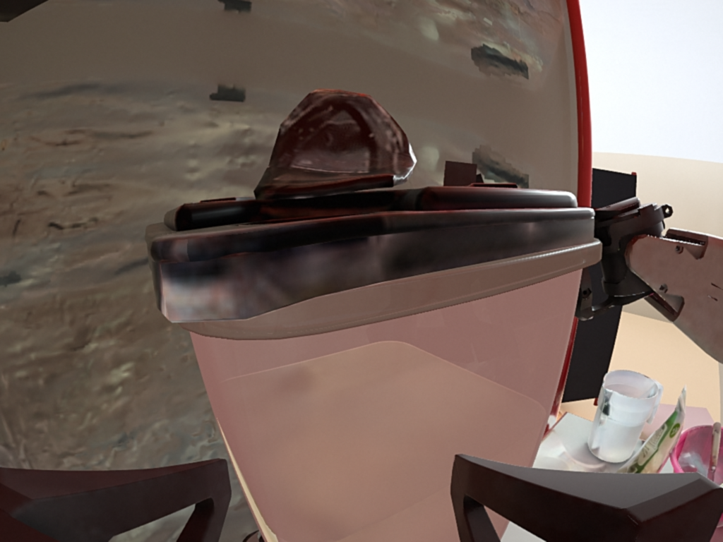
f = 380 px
Could you estimate how far the white pitcher seen at 610,432 is from the camera? Answer in centimetres.
Answer: Somewhere near 56.7 centimeters.
Now determine: the point at 337,124 or the point at 464,211, which is farther from the camera?
Answer: The point at 337,124 is more distant.
Which has the larger depth value, the point at 458,175 or the point at 370,226?
Answer: I think the point at 458,175.
Checking: how far is the white pitcher seen at 610,432 from the point at 482,255? Answer in centimetres.
Answer: About 73.7 centimeters apart.
which of the point at 482,255 and the point at 663,443 does the camera see from farther away
Answer: The point at 663,443 is further away.
Distance of the point at 458,175 relative to the point at 464,211? Answer in centimetres.
Answer: Just about 18.2 centimeters.
From the camera, how far is the point at 217,208? Answer in centimetres.
Answer: I'd estimate 9.5 centimeters.
